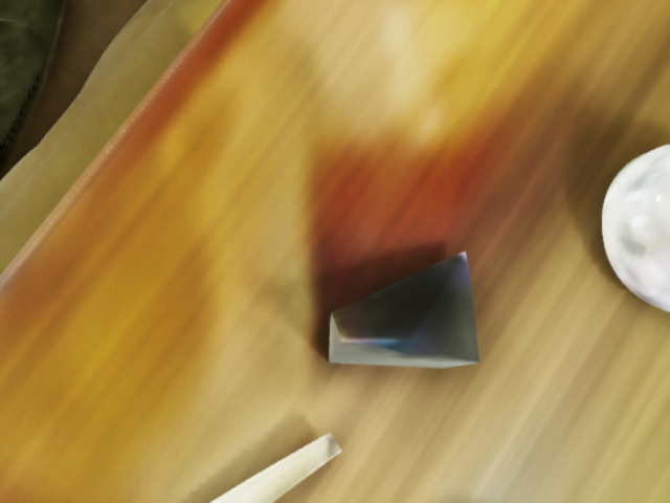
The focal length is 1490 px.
Distance from camera: which is greater, the black angular block at (432, 320) or the spot at pixel (580, 35)?
spot at pixel (580, 35)
What's the distance to the spot at pixel (617, 92) from the camera position, in inches? Leave out the unit.
26.8
What distance is the spot at pixel (463, 408) from the camera at, in inches? Leave out the unit.
24.6
Ranking the spot at pixel (10, 97) and the spot at pixel (583, 204) by distance from the camera, which comes out farther?
spot at pixel (10, 97)
What's the camera's distance to the spot at pixel (503, 498), in inches? Leave out the unit.
24.3
If you measured straight from the black angular block at (432, 320) to the spot at pixel (10, 97) with a ruler, what would you get, in inches? Leave out the unit.
25.6
Please tell me the depth of the spot at pixel (526, 418) as seen from the camera. [inches] Leave out the unit.
24.8
Distance from the spot at pixel (526, 418) to the spot at pixel (580, 35), in inches? Leave out the unit.
7.1
